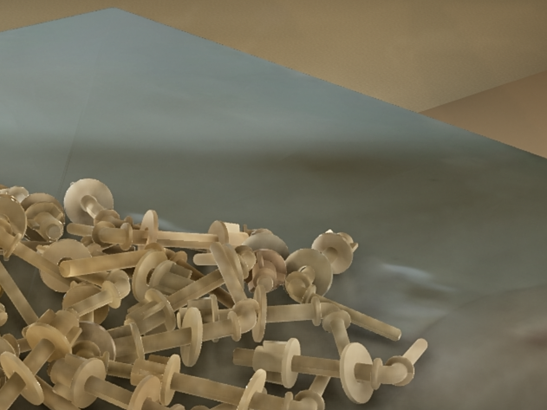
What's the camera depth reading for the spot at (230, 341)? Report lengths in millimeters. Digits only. 789
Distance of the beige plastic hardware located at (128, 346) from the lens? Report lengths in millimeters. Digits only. 747
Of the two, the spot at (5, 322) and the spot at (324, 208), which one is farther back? spot at (324, 208)
